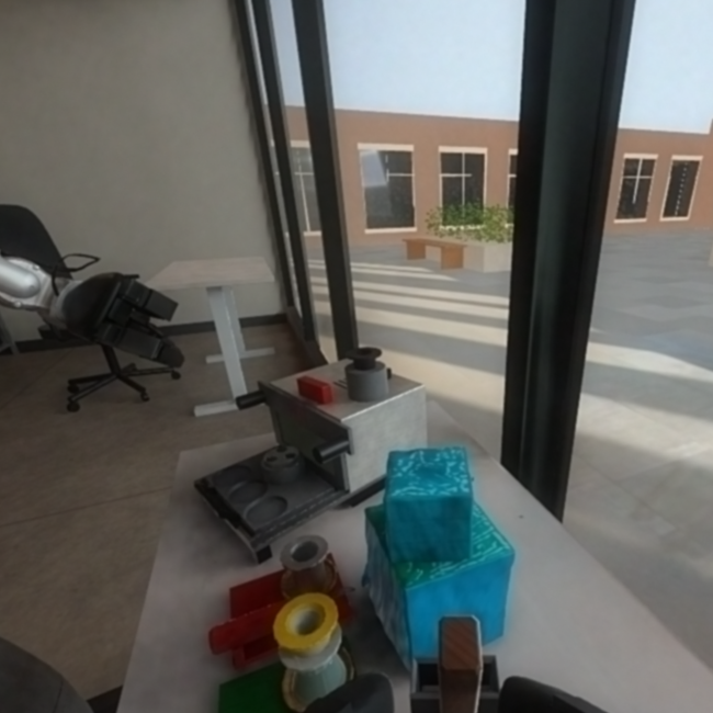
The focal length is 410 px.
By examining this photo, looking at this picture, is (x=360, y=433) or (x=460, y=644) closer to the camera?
(x=460, y=644)

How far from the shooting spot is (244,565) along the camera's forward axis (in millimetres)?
408

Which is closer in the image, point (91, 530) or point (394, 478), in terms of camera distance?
point (394, 478)

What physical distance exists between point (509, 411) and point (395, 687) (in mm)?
343

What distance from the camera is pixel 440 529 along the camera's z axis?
250 millimetres

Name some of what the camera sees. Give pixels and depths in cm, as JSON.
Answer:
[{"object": "lifter", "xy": [454, 675], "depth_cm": 13.6}, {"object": "dark grey flanged cylinder", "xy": [360, 385], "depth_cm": 45.6}, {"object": "beaker", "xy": [312, 570], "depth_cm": 34.6}]

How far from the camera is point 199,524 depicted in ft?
1.567

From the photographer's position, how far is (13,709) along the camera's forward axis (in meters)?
0.469

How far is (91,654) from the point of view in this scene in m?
1.161

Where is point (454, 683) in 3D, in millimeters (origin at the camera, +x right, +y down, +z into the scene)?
(39, 129, 140)

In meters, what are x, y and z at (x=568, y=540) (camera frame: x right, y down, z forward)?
(0.219, 0.191, 0.363)

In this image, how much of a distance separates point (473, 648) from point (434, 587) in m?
0.115

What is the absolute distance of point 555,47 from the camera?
370mm

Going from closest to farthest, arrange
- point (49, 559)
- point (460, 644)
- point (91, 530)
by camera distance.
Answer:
point (460, 644) < point (49, 559) < point (91, 530)

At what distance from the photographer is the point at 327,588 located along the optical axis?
351 millimetres

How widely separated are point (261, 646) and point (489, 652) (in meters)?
0.177

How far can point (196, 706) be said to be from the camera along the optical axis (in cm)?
28.7

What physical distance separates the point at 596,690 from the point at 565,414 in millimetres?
324
